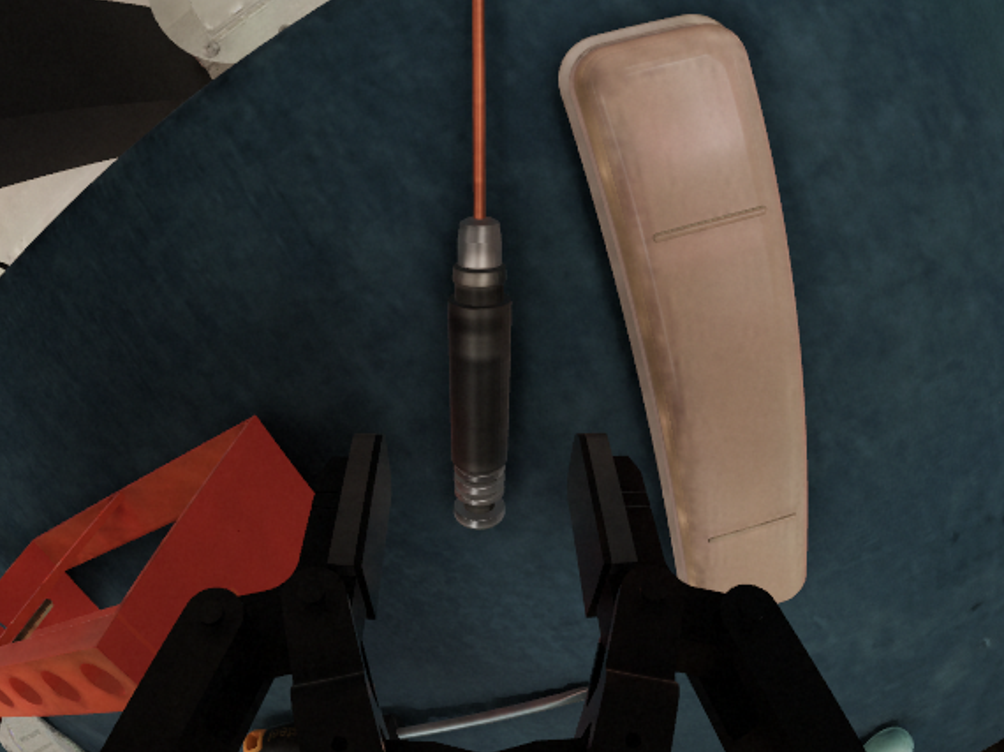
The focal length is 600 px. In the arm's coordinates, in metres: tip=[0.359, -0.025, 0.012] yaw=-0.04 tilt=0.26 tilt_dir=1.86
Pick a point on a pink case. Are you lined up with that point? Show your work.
Pink case: at (680, 88)
Spot straight below the gripper: (488, 407)
Error right in the picture: about 0.044 m
Error up in the picture: about 0.087 m
Picture right, in the arm's axes = (cos(yaw), sin(yaw)) = (cos(-0.04), sin(-0.04)) = (0.999, -0.040)
Picture up, in the arm's axes = (-sin(yaw), cos(yaw)) = (0.040, 0.999)
Move = error right * picture right + error up * picture up = 0.044 * (0.999, -0.040) + 0.087 * (0.040, 0.999) = (0.047, 0.085) m
New position = tip + move = (0.359, -0.025) + (0.047, 0.085) = (0.406, 0.060) m
Length of the move = sqrt(0.047^2 + 0.085^2) = 0.097 m
Lined up (within 0.02 m)? 0.097 >= 0.02, so no
